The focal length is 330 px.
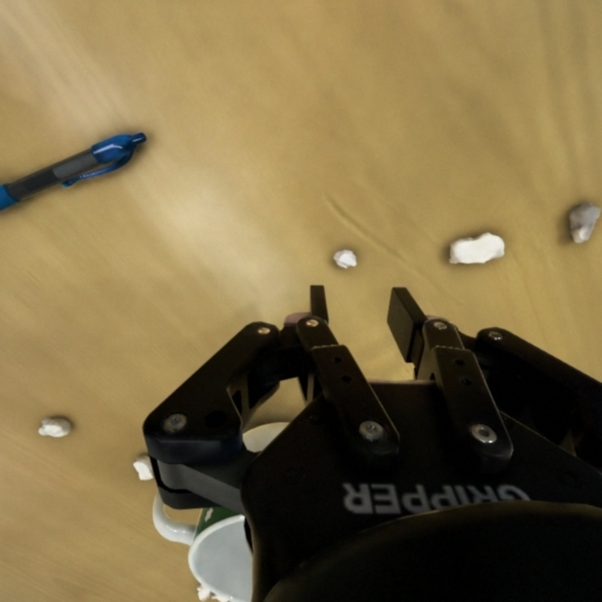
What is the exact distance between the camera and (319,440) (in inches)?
3.12

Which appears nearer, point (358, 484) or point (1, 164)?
point (358, 484)

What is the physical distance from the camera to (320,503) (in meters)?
0.065

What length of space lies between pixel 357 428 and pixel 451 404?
1.05 inches

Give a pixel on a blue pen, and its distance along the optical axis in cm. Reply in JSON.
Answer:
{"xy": [38, 179], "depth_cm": 18.1}

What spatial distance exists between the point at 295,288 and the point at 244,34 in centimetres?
13.9

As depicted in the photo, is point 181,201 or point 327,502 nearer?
point 327,502

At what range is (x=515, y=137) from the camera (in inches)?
7.11

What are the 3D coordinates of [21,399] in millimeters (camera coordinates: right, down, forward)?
(-230, 81, 268)

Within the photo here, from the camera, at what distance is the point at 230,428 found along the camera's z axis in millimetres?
79

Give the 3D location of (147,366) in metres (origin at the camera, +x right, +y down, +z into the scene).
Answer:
(-0.119, 0.051, 0.253)

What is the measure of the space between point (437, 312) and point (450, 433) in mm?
164

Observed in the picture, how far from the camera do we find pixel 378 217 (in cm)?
20.1

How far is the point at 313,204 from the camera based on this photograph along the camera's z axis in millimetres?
197

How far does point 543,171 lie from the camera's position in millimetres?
188

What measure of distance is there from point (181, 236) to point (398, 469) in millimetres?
183

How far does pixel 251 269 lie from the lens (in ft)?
0.709

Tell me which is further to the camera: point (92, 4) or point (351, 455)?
point (92, 4)
